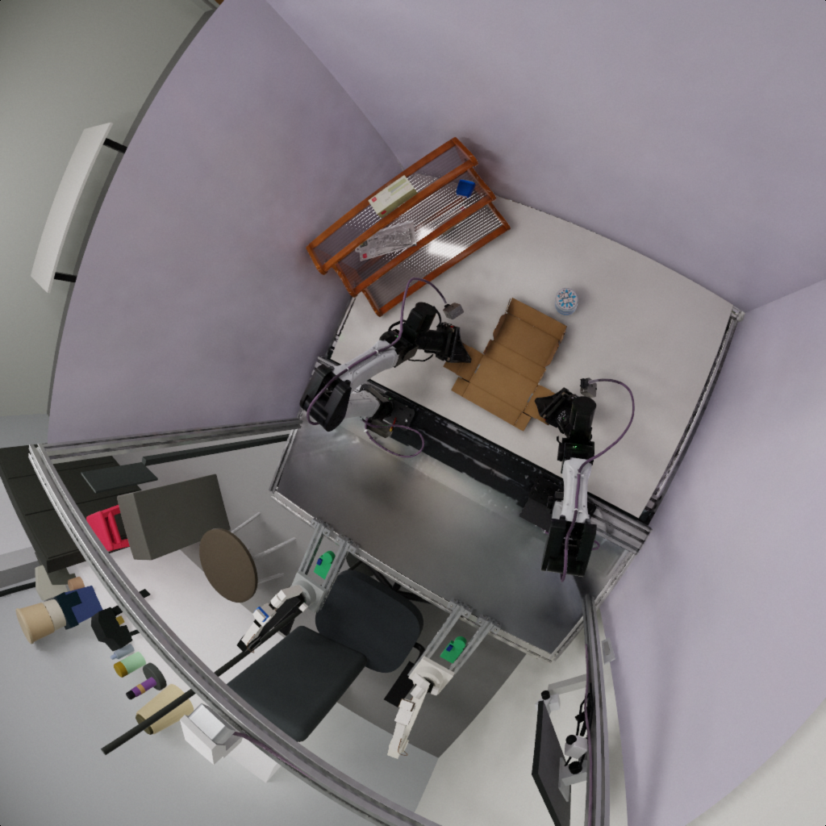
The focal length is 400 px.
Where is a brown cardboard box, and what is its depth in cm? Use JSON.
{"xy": [514, 344], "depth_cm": 112.2}
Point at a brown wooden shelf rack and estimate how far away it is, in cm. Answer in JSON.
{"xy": [429, 224], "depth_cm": 102.9}
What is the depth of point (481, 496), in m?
1.178
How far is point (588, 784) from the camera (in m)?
0.426
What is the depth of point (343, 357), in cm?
130.7
